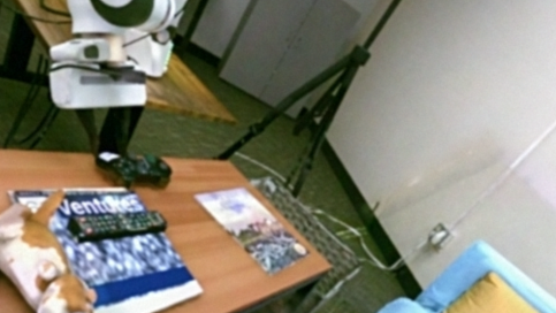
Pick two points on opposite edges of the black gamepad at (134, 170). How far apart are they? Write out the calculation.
True size ≈ 14.1 cm
Edge pixels: (102, 169), (172, 172)
Size in the image = √((172 - 102)² + (172 - 169)²) = 70 px
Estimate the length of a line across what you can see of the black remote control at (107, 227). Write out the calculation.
True size ≈ 16.7 cm
Edge pixels: (68, 230), (167, 223)
Size in the image = √((167 - 68)² + (230 - 223)²) = 99 px
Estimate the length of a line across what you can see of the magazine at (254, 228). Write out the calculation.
True size ≈ 25.7 cm
Edge pixels: (218, 192), (290, 264)
Size in the image = √((290 - 218)² + (264 - 192)²) = 102 px
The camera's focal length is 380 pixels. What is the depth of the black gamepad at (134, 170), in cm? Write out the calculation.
Distance from the camera = focal length · true size / size in the image = 380 · 14.1 / 70 = 76.5 cm
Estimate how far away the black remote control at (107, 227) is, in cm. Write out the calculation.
Distance from the camera = focal length · true size / size in the image = 380 · 16.7 / 99 = 64.1 cm
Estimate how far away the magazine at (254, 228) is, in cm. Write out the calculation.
Distance from the camera = focal length · true size / size in the image = 380 · 25.7 / 102 = 95.7 cm
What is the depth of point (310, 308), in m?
1.09
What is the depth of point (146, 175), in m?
0.78
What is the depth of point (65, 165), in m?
0.72
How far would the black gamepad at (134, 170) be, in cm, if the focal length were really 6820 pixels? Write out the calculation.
Distance from the camera = focal length · true size / size in the image = 6820 · 14.1 / 70 = 1373.7 cm
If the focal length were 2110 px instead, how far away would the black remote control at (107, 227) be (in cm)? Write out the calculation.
Distance from the camera = focal length · true size / size in the image = 2110 · 16.7 / 99 = 355.9 cm
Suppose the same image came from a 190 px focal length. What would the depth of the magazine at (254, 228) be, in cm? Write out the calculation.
Distance from the camera = focal length · true size / size in the image = 190 · 25.7 / 102 = 47.9 cm
